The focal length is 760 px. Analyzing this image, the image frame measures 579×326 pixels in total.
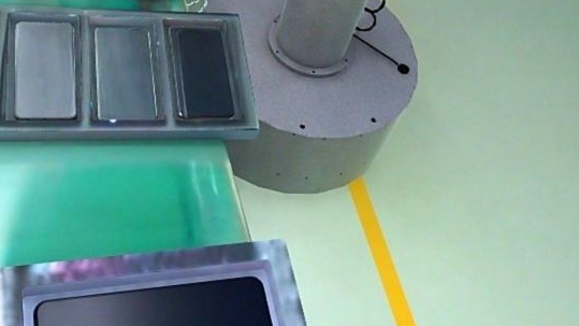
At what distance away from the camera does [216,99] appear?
1.00 meters

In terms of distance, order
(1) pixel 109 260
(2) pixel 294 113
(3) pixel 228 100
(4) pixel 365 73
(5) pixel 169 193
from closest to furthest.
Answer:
(1) pixel 109 260 < (5) pixel 169 193 < (3) pixel 228 100 < (2) pixel 294 113 < (4) pixel 365 73

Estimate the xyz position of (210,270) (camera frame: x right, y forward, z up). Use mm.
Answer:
(-58, 552, -78)

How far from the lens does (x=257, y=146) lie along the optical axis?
159.5 cm

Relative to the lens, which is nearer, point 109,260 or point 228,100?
point 109,260

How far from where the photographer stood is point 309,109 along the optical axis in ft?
5.17

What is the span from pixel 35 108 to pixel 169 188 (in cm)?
19.1

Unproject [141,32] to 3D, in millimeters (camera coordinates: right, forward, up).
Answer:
(-202, 1031, 177)

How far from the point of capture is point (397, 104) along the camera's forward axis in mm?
1639

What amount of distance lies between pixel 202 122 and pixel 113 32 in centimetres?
18.6

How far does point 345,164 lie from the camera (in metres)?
1.66

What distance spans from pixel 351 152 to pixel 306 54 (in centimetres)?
22.9

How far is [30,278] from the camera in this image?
50.9 cm

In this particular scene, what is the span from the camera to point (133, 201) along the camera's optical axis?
2.952ft

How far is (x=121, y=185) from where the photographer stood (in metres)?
0.91

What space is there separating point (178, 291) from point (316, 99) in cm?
108.8

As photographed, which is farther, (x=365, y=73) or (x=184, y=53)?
(x=365, y=73)
